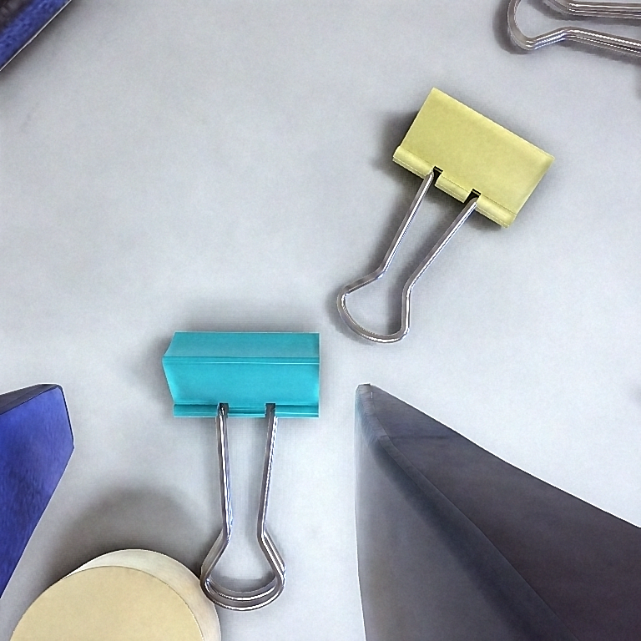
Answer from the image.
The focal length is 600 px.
**Question:** Along the viewing direction, how far away is pixel (209, 158), in centimeters?
**Answer:** 12.1cm.

**Question:** From where this photo was taken, how far away is the yellow clip at (463, 159), in centimeters?
**Answer:** 11.4cm.

**Question:** In this picture, how far from the camera is the teal clip at (238, 381), in centimeters?
**Answer:** 10.3cm.

**Question:** Is pixel (583, 410) nearer than 30cm to the camera or not? Answer yes or no.
**Answer:** Yes.

**Question:** Guess how far pixel (561, 32) is from the lens. (in centimeters)
**Answer:** 12.2cm.

**Question:** Tell me the distance between pixel (583, 410) and the yellow clip at (463, 159). (in centimeters)
**Answer:** 5.3cm.

